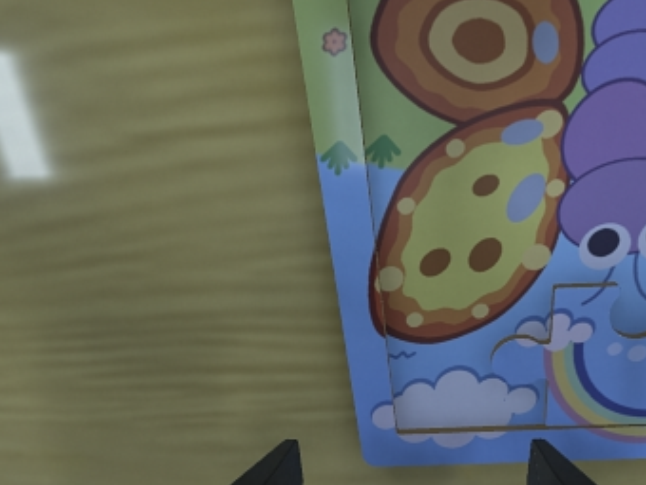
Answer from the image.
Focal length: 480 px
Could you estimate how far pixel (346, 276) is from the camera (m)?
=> 0.118 metres
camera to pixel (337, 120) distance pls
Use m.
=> 0.106 metres
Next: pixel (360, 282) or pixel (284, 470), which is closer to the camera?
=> pixel (284, 470)
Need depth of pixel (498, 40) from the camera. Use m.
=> 0.096 metres
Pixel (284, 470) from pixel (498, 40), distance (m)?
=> 0.097 metres
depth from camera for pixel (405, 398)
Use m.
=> 0.130 metres
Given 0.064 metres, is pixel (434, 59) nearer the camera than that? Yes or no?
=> no
